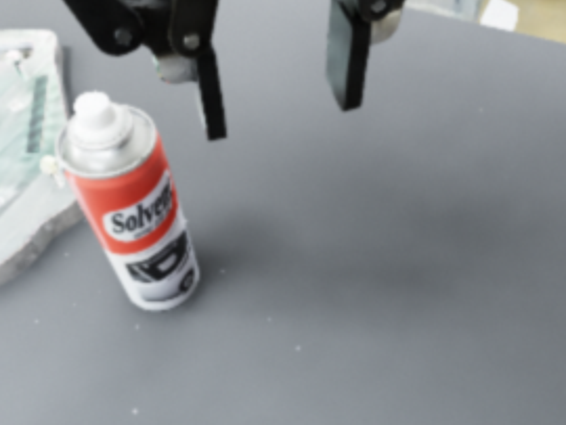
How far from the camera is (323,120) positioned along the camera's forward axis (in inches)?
19.35

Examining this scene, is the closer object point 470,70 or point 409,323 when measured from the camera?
point 409,323

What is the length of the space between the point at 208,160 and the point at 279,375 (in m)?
0.199

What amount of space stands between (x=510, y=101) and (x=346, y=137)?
157 mm

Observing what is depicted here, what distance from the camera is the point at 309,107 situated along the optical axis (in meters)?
0.501

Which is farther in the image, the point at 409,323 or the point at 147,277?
the point at 409,323

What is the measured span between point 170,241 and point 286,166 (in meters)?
0.159

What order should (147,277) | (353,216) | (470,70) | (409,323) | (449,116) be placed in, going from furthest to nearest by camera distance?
(470,70) → (449,116) → (353,216) → (409,323) → (147,277)

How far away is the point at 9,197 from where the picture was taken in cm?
41.6

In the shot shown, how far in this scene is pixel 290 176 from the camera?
0.452m

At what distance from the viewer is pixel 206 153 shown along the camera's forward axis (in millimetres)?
469

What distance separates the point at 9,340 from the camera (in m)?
0.368

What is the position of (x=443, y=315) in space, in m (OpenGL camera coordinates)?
(0.112, -0.072, -0.373)

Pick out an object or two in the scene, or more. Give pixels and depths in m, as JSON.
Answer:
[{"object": "cylindrical container", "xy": [133, 155], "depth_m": 0.274}]

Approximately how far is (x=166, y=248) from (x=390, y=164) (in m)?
0.216

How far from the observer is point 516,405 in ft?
1.094

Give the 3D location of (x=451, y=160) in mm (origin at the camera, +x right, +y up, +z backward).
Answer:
(142, 42, -461)

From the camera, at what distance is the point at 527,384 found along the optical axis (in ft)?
1.121
